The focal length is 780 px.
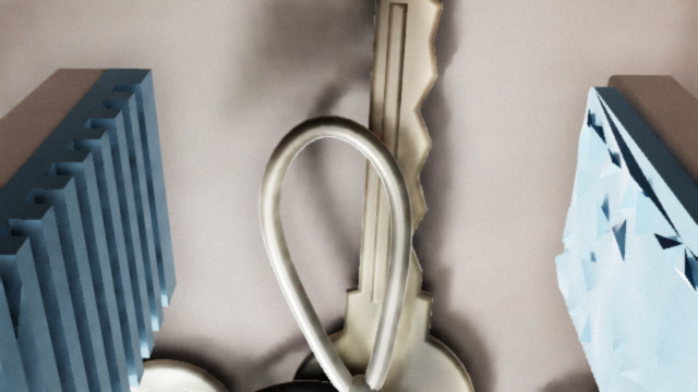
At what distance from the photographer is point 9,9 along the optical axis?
0.090 meters

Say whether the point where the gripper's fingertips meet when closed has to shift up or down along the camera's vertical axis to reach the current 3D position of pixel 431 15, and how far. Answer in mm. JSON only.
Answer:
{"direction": "up", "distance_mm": 19}

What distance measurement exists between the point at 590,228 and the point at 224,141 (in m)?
0.044

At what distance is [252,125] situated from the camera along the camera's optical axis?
9.2 cm

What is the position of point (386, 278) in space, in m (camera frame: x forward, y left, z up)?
(0.091, -0.004, -0.010)

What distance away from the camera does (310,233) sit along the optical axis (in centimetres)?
9.5

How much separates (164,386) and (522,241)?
48 mm

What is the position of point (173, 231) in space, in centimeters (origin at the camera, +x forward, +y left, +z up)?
(9.5, 2.1, -0.4)

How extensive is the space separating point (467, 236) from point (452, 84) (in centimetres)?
1.9

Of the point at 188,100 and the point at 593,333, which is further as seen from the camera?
the point at 188,100

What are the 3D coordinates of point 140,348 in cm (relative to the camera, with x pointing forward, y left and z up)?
(7.0, 1.9, -1.4)

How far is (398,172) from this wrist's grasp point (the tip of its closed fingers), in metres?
0.011

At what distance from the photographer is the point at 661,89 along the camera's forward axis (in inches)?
2.70

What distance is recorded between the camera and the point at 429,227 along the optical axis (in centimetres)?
9.5

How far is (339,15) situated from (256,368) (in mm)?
45

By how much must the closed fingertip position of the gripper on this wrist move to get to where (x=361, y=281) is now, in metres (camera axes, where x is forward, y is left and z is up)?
(0.016, 0.000, -0.011)

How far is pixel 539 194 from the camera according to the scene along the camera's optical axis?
9.4 centimetres

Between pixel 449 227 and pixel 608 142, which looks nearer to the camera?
pixel 608 142

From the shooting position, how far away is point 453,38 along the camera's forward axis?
90 mm

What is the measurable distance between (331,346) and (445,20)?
4.0cm

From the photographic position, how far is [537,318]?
0.319 feet

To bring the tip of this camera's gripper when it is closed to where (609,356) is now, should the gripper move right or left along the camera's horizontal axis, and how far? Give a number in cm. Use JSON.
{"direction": "right", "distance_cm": 2.0}

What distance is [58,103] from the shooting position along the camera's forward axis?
6.5 cm
